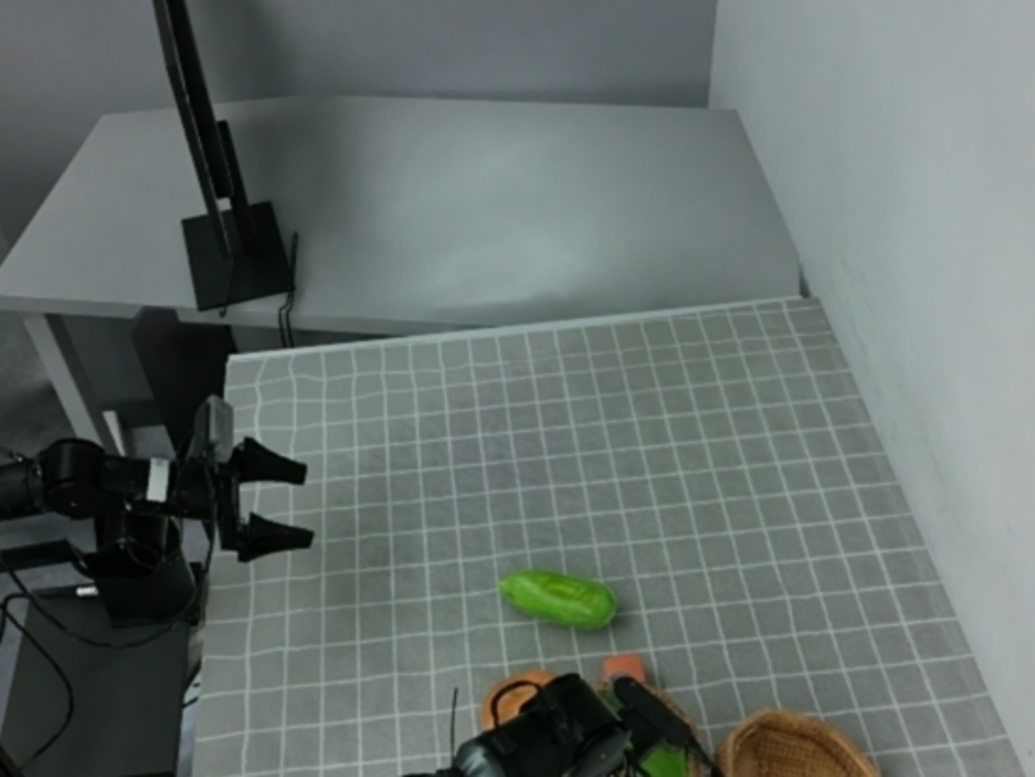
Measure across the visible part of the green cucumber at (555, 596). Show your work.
True size ≈ 12.7 cm
Opposite edges: (499, 582), (614, 611)
Size in the image = √((614 − 499)² + (611 − 582)²) = 119 px
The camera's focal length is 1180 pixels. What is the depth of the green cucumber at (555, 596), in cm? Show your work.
Depth = focal length × true size / size in the image = 1180 × 12.7 / 119 = 125.9 cm
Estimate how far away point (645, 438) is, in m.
1.447
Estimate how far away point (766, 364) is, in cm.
152.1
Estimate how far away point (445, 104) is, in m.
1.985
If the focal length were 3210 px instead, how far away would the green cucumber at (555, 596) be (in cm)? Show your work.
Depth = focal length × true size / size in the image = 3210 × 12.7 / 119 = 342.6 cm
